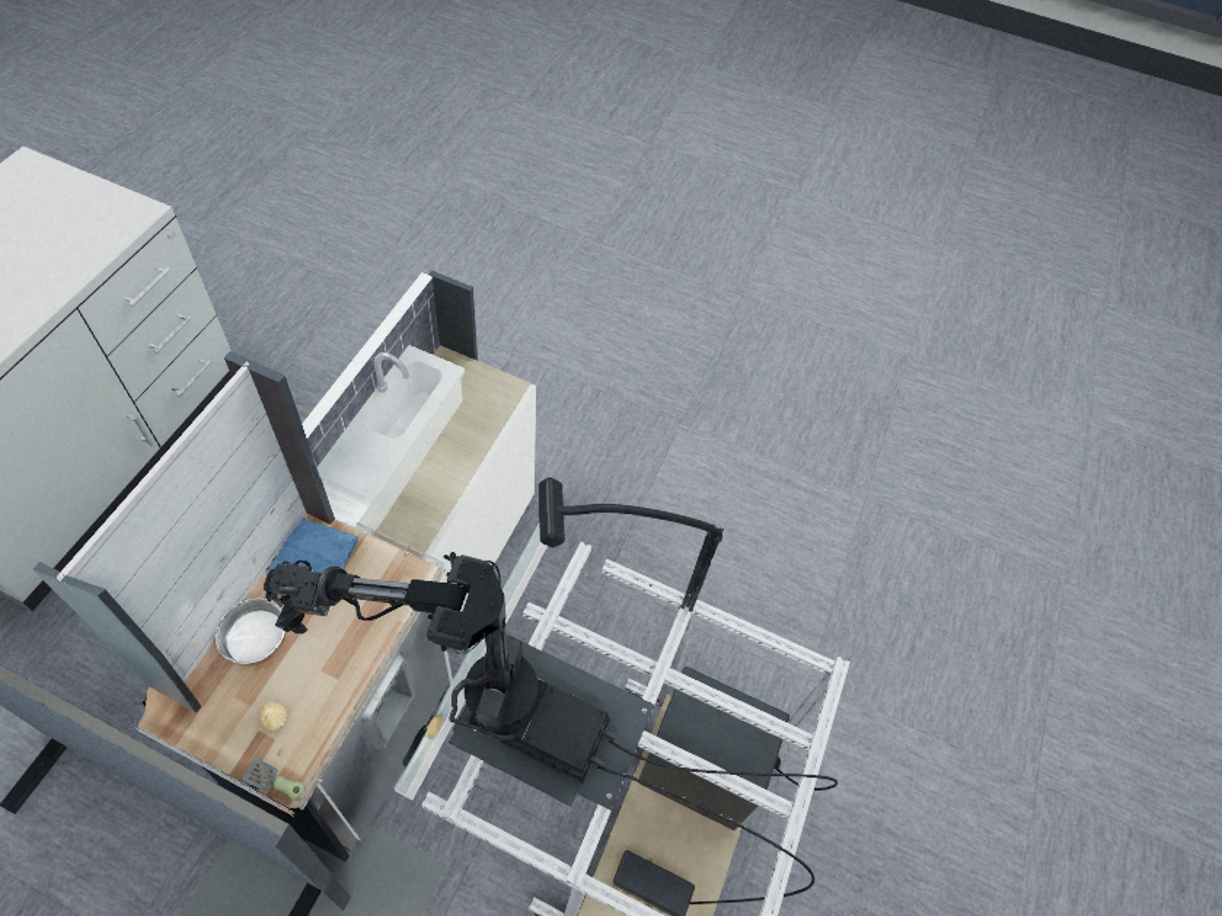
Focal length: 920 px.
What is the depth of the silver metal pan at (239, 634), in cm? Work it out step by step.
True span ≈ 10.6 cm
Opposite edges: (251, 598), (251, 666)
Span in pixels = 666 - 598 = 68 px
Distance = focal length * true span / span in pixels = 920 * 10.6 / 68 = 143.4 cm
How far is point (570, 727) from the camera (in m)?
1.308
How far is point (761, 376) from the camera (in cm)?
253.5
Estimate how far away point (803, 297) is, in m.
2.720
